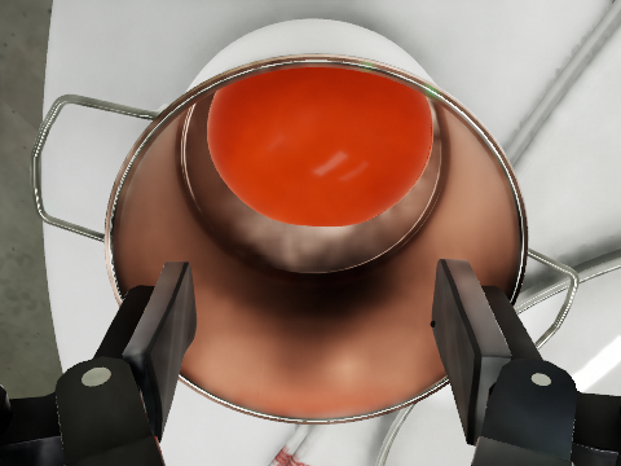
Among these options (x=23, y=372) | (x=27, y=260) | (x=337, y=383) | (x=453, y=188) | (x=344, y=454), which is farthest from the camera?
(x=23, y=372)

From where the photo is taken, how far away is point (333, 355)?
0.175 metres

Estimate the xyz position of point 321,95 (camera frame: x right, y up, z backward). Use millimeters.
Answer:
(2, 30, -129)

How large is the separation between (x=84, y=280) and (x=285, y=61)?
13.6 cm

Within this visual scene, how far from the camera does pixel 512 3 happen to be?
0.170 metres

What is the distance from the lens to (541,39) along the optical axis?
17.5 centimetres

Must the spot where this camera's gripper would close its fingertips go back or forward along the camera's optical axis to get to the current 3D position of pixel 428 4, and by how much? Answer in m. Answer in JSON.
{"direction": "forward", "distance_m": 0.023}

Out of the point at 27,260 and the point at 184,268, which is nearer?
the point at 184,268

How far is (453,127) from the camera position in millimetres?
174

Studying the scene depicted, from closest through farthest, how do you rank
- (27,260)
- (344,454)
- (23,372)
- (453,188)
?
(453,188)
(344,454)
(27,260)
(23,372)

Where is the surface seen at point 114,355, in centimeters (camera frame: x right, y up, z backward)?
(-3.7, -2.3, -11.2)

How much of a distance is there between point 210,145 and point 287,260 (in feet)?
0.229

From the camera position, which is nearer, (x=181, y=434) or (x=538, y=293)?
(x=538, y=293)

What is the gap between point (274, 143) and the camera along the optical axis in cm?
13.2

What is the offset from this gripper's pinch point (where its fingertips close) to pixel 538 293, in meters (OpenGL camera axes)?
(0.074, -0.009, -0.050)

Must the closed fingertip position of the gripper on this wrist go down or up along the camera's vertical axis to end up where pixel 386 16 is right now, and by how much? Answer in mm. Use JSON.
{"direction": "up", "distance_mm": 73}

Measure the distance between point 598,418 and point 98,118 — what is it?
6.19 inches

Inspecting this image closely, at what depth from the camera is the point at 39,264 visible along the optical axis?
1026mm

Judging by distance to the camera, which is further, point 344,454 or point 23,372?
point 23,372

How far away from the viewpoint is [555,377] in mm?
100

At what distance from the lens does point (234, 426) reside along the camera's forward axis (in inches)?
9.75

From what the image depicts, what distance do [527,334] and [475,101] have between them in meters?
0.089

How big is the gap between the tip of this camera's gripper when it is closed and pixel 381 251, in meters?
0.064

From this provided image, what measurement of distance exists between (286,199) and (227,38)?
0.063 metres

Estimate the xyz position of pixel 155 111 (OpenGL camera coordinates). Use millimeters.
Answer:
(-33, 26, -129)

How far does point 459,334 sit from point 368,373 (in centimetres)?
5.2

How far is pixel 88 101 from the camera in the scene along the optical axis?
12.5cm
